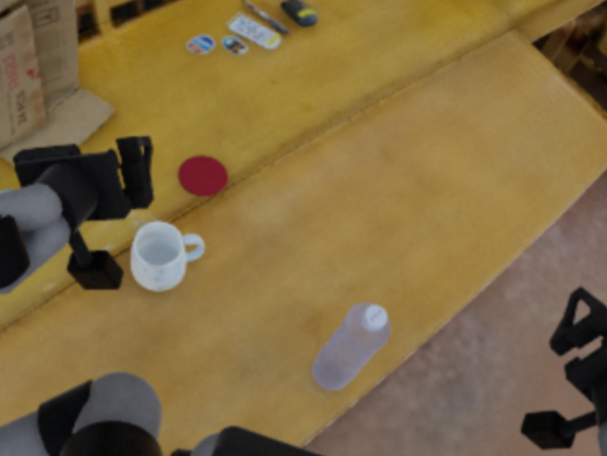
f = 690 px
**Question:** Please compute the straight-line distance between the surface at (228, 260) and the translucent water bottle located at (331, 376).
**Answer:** Approx. 0.9 feet

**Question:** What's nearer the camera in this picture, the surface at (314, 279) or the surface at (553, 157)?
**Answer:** The surface at (314, 279)

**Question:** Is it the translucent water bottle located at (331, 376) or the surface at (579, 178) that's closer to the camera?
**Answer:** The translucent water bottle located at (331, 376)

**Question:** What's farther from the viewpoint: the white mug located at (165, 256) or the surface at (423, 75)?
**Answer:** The surface at (423, 75)

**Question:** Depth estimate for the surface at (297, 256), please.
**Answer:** Approx. 4.1 feet

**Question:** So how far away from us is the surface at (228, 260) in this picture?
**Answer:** Approx. 4.0 feet

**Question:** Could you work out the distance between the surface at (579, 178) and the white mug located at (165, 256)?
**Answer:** Approx. 3.2 feet

